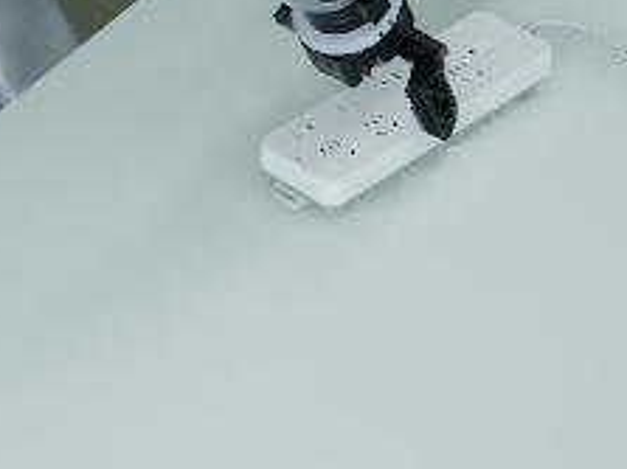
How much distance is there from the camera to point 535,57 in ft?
5.146

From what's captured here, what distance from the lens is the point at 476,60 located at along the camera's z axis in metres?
1.566

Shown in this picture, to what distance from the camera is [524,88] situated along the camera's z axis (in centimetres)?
157.0

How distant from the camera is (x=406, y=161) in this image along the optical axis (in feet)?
4.946

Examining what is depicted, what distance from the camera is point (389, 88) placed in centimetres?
154.2

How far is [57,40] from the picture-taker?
1.688 meters

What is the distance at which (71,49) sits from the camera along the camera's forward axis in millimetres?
1697

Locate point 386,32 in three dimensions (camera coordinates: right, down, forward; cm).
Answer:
(4.3, -12.1, 142.7)

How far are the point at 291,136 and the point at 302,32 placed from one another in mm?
89

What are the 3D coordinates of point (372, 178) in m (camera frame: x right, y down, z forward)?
(0.037, -0.035, 1.489)

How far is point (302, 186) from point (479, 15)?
0.207 m

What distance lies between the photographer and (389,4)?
4.627 ft

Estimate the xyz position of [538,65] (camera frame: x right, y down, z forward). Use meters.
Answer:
(0.147, -0.110, 1.570)

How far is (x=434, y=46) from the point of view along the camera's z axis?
1438 mm

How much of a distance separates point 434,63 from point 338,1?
8.0 cm

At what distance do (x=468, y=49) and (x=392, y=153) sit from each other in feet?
0.400
